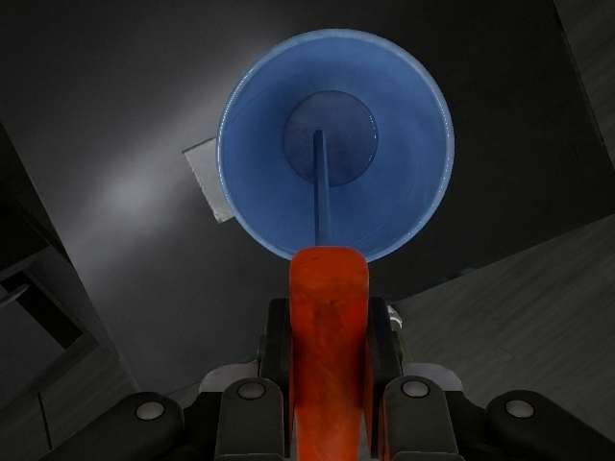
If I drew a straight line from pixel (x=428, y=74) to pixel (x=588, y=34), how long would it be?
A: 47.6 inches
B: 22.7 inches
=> A
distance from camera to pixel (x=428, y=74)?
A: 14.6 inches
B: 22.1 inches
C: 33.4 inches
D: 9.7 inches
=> D
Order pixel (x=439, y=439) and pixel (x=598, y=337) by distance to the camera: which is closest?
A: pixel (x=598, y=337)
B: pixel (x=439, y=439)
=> B
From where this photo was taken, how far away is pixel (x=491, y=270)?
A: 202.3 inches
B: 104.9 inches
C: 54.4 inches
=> C
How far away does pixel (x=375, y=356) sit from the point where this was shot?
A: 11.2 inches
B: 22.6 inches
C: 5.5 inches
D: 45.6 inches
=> C
